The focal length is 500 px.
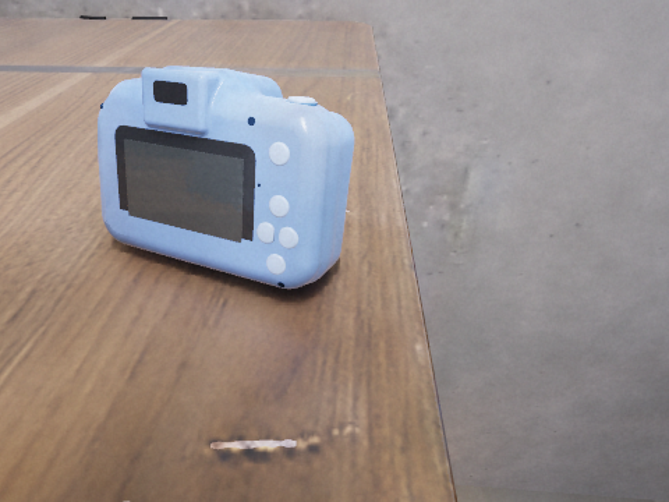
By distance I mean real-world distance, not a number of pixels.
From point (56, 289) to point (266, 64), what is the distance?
289 mm

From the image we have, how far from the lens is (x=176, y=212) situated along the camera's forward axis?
0.152 m

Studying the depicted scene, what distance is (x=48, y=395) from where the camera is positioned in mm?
119

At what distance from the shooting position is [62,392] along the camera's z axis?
12.0 centimetres

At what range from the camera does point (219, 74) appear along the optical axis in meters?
0.139

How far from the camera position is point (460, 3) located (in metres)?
0.550

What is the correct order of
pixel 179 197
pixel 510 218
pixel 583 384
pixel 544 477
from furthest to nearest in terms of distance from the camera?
pixel 544 477
pixel 583 384
pixel 510 218
pixel 179 197

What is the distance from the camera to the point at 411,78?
1.954 ft

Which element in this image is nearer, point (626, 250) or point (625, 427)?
point (626, 250)

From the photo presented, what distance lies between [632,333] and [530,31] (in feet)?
1.637

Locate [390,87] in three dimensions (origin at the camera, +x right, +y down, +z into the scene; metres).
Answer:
(0.066, -0.195, 0.602)

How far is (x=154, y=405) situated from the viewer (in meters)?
0.118

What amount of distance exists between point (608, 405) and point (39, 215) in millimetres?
951

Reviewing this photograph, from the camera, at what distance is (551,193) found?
671mm

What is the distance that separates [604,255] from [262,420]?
0.722 meters

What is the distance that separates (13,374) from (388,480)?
0.097 m

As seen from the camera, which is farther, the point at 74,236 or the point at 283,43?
the point at 283,43

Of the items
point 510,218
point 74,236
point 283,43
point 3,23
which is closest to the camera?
point 74,236

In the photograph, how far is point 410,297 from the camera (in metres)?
0.156

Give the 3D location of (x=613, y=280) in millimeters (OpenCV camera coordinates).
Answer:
(400, 43, 745)

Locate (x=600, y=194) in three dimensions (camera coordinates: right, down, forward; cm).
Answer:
(34.2, -7.3, 67.0)

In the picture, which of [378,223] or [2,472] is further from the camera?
[378,223]

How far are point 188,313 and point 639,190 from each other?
26.83 inches
